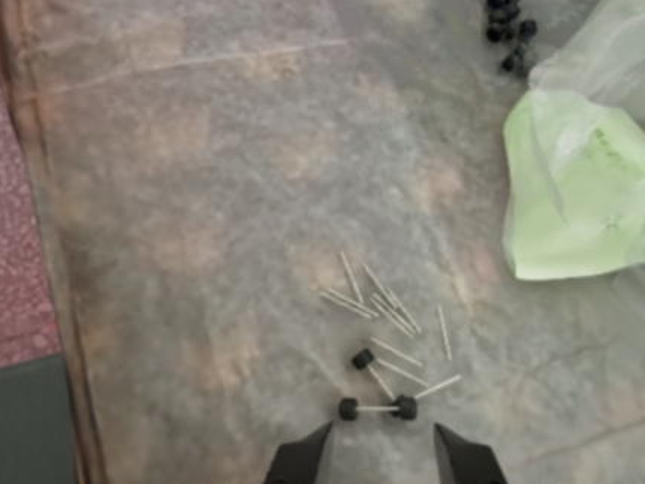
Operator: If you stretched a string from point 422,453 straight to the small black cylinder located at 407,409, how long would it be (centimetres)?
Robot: approximately 2.7 cm
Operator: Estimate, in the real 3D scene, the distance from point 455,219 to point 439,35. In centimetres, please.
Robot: approximately 10.0 cm
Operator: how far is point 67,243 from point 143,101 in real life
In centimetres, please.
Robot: approximately 7.0 cm
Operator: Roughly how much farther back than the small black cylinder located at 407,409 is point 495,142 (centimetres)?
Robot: approximately 5.7 cm
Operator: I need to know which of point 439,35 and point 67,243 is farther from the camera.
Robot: point 439,35
